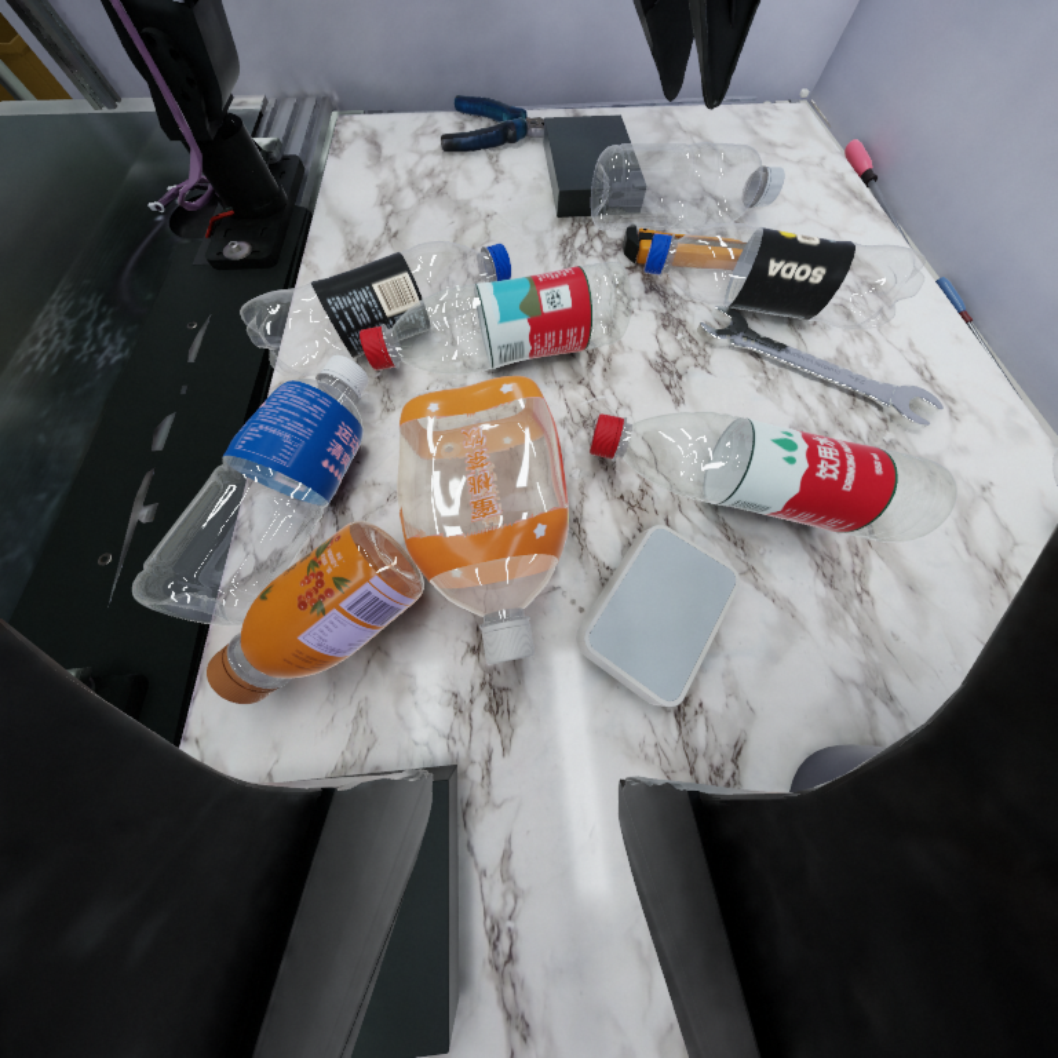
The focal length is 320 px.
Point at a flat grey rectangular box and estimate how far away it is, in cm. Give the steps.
Pixel: (661, 617)
Edges: (619, 681), (703, 548)
Size in the image = √((703 - 619)² + (681 - 548)²) = 157 px
Real size ≈ 10.8 cm
Distance from the camera = focal length · real size / size in the image = 320 · 10.8 / 157 = 22.0 cm
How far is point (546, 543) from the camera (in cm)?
19.3
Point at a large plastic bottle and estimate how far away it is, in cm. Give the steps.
Pixel: (485, 489)
Edges: (465, 386), (502, 629)
Size in the image = √((502 - 465)² + (629 - 386)²) = 246 px
Real size ≈ 16.7 cm
Distance from the camera = focal length · real size / size in the image = 320 · 16.7 / 246 = 21.7 cm
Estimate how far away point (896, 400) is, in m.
0.286
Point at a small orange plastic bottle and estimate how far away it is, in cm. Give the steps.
Pixel: (306, 615)
Edges: (284, 571), (351, 654)
Size in the image = √((351 - 284)² + (654 - 571)²) = 107 px
Real size ≈ 6.1 cm
Distance from the camera = focal length · real size / size in the image = 320 · 6.1 / 107 = 18.2 cm
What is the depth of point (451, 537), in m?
0.192
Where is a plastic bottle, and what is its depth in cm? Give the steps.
Pixel: (721, 469)
Edges: (773, 516), (793, 429)
Size in the image = √((793 - 773)² + (516 - 429)²) = 89 px
Real size ≈ 6.0 cm
Distance from the camera = focal length · real size / size in the image = 320 · 6.0 / 89 = 21.6 cm
